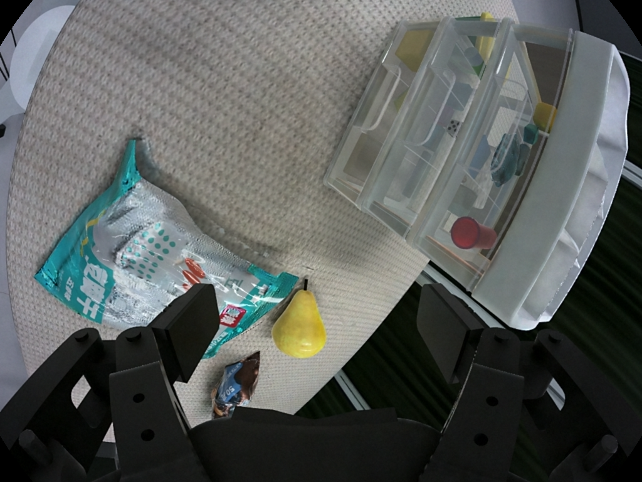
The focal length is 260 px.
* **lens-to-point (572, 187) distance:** 9.1 cm
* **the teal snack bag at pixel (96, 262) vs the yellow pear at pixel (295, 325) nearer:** the teal snack bag
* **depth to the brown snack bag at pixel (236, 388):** 30.3 cm
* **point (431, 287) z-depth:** 9.1 cm
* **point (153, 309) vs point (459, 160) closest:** point (459, 160)
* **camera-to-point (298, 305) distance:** 31.2 cm
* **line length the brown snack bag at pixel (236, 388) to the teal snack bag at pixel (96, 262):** 24.9 cm
